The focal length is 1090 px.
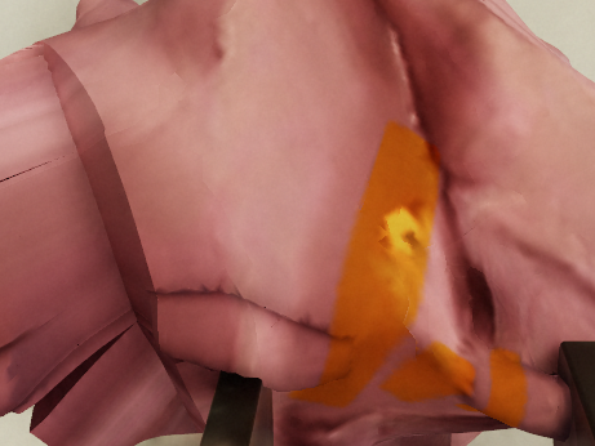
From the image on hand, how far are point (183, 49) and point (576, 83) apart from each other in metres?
0.07

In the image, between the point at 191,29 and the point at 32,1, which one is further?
the point at 32,1

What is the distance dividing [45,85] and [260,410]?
0.10 meters

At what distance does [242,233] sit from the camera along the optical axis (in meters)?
0.19

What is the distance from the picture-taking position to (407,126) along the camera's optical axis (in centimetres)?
20.5

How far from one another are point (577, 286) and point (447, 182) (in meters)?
0.03

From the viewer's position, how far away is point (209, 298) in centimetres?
17.7

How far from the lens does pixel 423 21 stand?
0.20m

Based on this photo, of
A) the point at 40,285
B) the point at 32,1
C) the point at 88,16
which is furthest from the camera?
the point at 32,1

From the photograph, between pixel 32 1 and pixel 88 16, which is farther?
pixel 32 1

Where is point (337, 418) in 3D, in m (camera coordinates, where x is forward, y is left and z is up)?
(0.208, -0.008, -0.037)

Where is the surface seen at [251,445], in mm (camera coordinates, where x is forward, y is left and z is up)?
(159, 7, -32)

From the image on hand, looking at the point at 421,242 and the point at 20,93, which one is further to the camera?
the point at 20,93

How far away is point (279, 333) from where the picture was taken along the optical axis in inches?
6.85

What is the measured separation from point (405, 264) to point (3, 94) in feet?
0.31

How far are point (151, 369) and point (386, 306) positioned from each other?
2.47 inches

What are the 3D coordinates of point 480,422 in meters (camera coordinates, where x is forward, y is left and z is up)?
(0.200, -0.034, -0.037)

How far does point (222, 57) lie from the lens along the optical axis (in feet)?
0.64

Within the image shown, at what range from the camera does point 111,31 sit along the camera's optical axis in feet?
0.70

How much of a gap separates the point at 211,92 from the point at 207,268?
32 millimetres

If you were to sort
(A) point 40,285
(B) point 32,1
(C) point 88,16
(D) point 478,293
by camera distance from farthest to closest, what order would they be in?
(B) point 32,1, (C) point 88,16, (A) point 40,285, (D) point 478,293

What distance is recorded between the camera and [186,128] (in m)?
0.19

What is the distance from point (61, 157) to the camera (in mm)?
234
